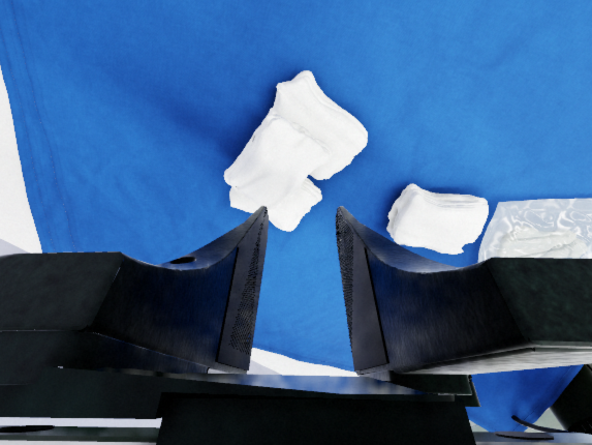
L/R offset from the fingertips to the spot at pixel <410, 40>	76mm right.
tool tip to the spot at pixel <537, 63>	197mm.
approach-axis distance from the jaw tips to the spot at pixel <410, 40>	113mm.
